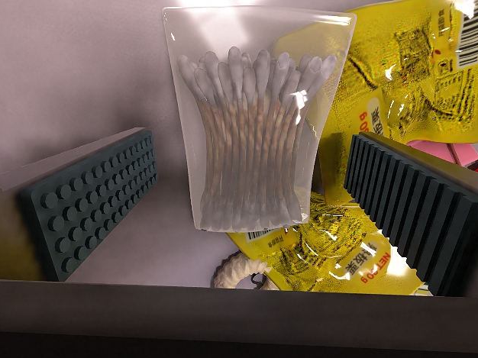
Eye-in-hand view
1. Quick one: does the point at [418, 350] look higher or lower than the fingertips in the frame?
lower
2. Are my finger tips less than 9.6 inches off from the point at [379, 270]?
yes
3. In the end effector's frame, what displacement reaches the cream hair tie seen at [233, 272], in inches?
left 0.4 inches; down 3.0 inches; forward 0.4 inches
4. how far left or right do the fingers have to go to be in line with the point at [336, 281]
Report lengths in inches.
right 1.9 inches
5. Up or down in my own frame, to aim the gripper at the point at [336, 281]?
down
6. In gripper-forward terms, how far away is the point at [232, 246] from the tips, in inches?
0.9 inches
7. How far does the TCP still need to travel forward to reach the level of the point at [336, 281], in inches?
0.3 inches
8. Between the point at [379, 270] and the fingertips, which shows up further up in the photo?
the fingertips
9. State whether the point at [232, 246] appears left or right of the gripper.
left
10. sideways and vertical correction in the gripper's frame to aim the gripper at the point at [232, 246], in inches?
left 0.4 inches; down 2.6 inches
